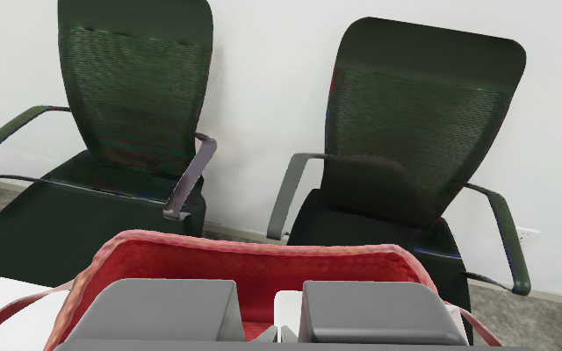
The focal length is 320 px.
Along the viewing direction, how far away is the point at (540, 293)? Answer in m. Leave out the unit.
1.380
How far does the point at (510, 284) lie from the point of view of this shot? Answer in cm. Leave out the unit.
137.7
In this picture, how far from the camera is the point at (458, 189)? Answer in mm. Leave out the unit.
877
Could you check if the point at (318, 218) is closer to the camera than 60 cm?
no
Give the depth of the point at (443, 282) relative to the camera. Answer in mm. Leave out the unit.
902
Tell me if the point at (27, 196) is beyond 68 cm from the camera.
yes
